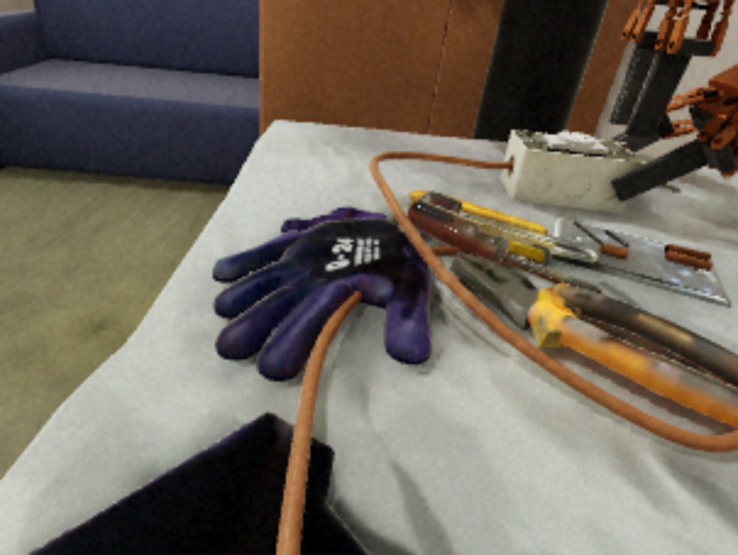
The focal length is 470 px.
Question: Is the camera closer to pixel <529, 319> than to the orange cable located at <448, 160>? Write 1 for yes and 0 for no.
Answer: 1

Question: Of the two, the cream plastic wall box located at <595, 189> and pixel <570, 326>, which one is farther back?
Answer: The cream plastic wall box located at <595, 189>.

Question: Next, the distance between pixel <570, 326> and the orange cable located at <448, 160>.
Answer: 0.224 m.

